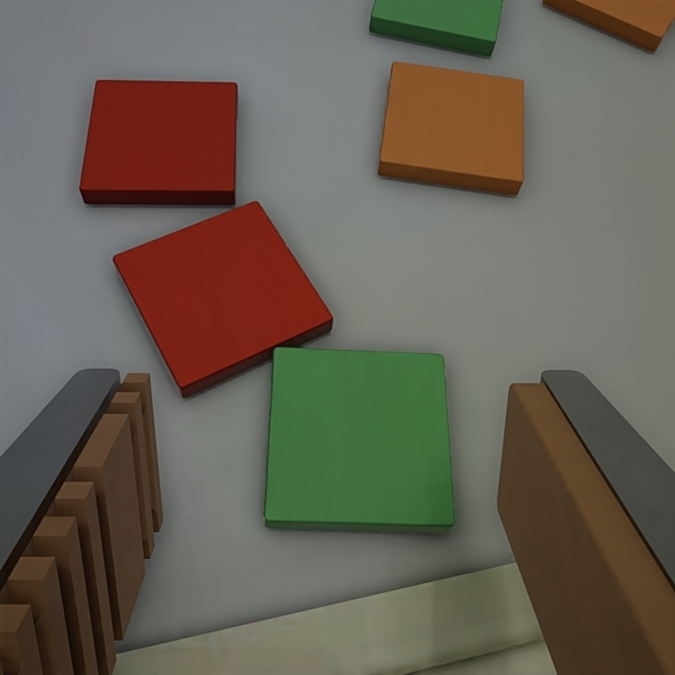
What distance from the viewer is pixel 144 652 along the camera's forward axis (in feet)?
0.280

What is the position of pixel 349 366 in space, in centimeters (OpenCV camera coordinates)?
(0.2, 0.4, 10.7)

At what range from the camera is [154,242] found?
115mm

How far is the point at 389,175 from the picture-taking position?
0.129 m

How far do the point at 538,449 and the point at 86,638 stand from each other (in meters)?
0.036

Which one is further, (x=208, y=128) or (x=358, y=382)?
(x=208, y=128)

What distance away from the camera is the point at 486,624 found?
0.293 feet

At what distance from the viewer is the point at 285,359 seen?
0.107 metres

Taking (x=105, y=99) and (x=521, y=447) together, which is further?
(x=105, y=99)

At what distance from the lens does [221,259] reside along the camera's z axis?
115 mm

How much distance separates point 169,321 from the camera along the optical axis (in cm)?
10.9

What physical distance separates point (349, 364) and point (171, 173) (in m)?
0.045

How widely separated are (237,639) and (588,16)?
135mm

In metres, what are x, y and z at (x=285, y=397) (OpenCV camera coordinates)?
(-0.007, 0.008, 0.104)

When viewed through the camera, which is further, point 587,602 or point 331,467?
point 331,467

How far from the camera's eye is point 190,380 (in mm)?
104
